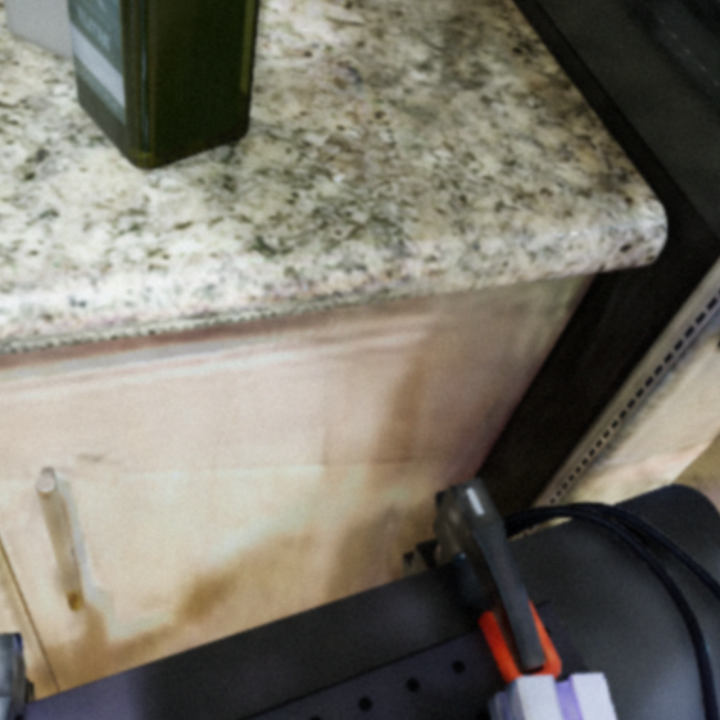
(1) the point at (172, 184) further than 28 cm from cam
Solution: Yes
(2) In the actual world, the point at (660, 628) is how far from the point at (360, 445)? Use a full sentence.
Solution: The direct distance between the point at (660, 628) and the point at (360, 445) works out to 27.2 cm.
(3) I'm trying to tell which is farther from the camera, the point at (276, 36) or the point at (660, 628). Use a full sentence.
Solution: Given the point at (276, 36) and the point at (660, 628), the farther one from the lens is the point at (276, 36).
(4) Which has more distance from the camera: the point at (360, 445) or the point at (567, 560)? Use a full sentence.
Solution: For the point at (567, 560) versus the point at (360, 445), the deeper object is the point at (360, 445).
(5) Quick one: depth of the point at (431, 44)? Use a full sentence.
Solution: Looking through the camera, the point at (431, 44) is about 54.5 cm away.
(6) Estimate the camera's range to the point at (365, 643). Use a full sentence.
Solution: By my estimate, the point at (365, 643) is 41.2 cm from the camera.
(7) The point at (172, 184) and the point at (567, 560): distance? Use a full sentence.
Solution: The point at (172, 184) and the point at (567, 560) are 29.6 cm apart.
